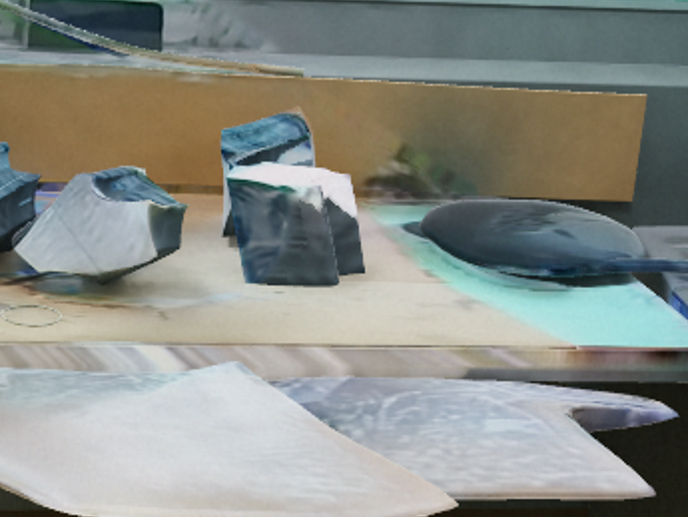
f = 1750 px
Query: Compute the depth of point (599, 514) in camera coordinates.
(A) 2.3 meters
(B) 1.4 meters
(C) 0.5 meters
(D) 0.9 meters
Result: A
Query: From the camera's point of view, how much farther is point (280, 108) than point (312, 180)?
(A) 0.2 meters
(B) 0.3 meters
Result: B
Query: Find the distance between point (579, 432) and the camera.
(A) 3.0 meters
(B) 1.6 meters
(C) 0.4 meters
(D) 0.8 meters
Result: B
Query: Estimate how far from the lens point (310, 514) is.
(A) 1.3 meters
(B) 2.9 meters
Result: A
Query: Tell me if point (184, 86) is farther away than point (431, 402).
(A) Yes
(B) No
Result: A
